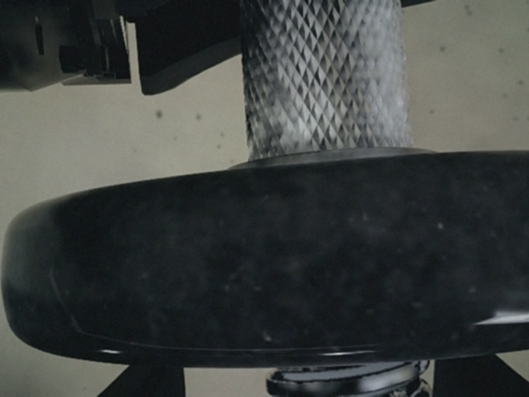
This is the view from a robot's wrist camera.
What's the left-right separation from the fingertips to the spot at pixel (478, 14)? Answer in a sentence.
The horizontal offset in the image from the tool tip to the spot at pixel (478, 14) is 5.9 centimeters right.
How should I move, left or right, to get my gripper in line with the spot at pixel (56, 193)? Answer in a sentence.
To center on the spot at pixel (56, 193), the arm must translate left.
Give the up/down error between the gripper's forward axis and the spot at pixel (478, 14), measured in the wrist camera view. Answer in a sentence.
The TCP, moving up or down in the tool frame to center on the spot at pixel (478, 14), needs to go 7.1 centimeters up.
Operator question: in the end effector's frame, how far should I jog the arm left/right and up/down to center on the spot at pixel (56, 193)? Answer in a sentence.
The alignment correction needed for the spot at pixel (56, 193) in the gripper frame is 12.7 centimeters left and 1.9 centimeters down.
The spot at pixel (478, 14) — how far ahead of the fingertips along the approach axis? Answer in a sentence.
Along where the gripper points, the separation between its tips and the spot at pixel (478, 14) is 10.0 centimeters.
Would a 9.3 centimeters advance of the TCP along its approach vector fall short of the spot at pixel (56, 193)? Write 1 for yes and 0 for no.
1
